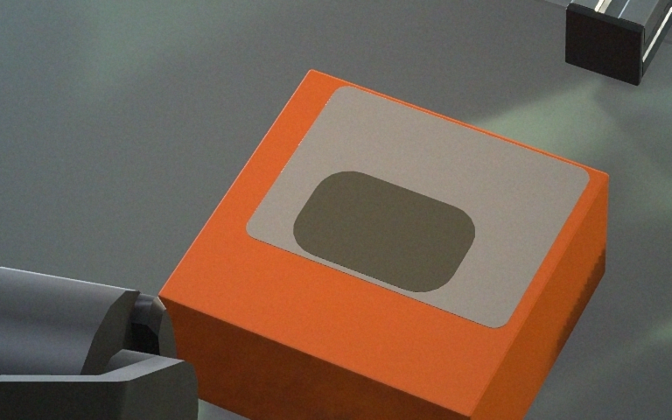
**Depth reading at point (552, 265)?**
88.9 centimeters

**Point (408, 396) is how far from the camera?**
86.2 centimeters

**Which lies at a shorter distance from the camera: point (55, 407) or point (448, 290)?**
point (55, 407)

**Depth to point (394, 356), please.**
87.0 centimeters

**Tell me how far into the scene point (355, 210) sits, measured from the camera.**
90.7 centimeters

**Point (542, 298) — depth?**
88.6 centimeters

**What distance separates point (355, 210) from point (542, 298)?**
7.1 centimeters

